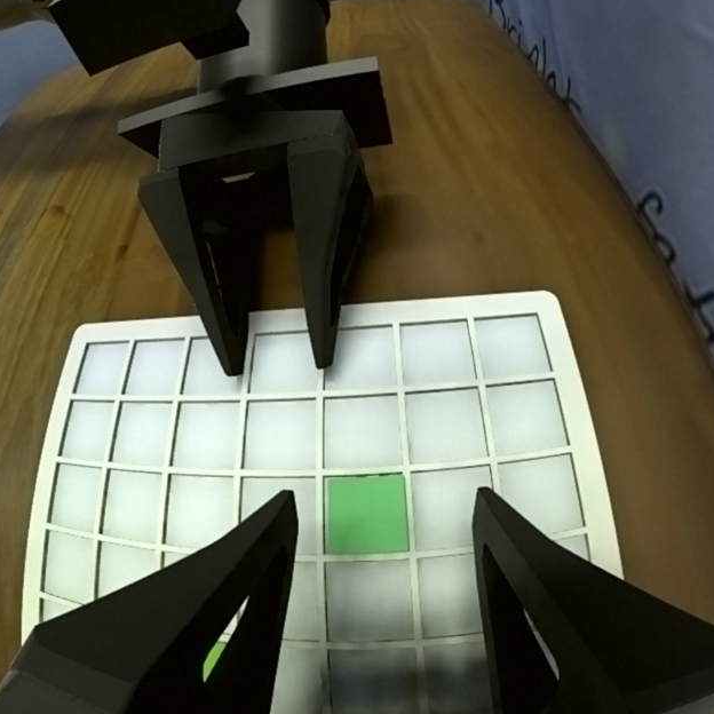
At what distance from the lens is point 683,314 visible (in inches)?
6.51

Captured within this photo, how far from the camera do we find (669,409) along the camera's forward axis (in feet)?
0.482

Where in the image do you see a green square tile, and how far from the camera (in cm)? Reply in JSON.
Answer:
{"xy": [362, 518], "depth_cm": 14.0}

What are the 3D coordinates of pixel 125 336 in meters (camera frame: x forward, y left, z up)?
(0.188, 0.107, 0.007)

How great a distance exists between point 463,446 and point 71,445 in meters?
0.163

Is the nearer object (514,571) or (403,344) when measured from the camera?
(514,571)

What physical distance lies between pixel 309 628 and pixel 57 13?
0.186 m

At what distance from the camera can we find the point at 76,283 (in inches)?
8.56

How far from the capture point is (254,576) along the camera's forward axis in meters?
0.078

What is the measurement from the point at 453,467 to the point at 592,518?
0.052 metres

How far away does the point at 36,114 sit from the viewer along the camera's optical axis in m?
0.367

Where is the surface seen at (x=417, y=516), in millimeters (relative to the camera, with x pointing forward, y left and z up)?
(142, -19, -54)

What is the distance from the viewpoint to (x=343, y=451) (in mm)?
156

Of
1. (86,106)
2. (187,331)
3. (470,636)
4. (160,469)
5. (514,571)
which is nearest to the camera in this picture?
(514,571)

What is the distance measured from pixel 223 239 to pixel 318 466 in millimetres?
105

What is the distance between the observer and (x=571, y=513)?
0.440 feet

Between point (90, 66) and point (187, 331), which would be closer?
point (90, 66)

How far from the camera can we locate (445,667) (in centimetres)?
11.6
